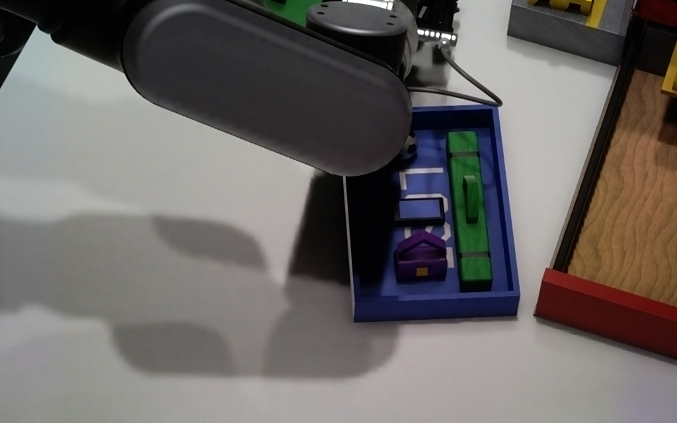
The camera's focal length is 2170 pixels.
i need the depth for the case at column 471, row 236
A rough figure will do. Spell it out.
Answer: one hundred thirty-eight centimetres
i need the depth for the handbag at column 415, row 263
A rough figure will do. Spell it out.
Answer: one hundred thirty-seven centimetres
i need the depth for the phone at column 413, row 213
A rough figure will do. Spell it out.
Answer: one hundred forty centimetres
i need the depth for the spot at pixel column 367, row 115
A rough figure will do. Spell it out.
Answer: one hundred eighteen centimetres
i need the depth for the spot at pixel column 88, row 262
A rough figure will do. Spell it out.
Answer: one hundred thirty-nine centimetres
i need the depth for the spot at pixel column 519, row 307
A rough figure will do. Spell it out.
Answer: one hundred thirty-eight centimetres
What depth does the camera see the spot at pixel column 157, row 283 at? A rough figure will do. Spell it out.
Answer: one hundred thirty-nine centimetres
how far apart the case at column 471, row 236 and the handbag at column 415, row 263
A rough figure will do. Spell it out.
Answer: four centimetres
